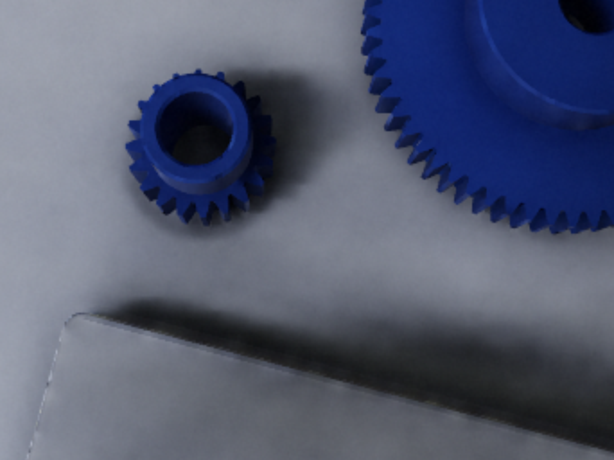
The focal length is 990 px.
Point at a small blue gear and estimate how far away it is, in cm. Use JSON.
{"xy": [198, 182], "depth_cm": 13.7}
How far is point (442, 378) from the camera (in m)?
0.16
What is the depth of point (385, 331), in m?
0.16
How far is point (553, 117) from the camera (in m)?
0.14
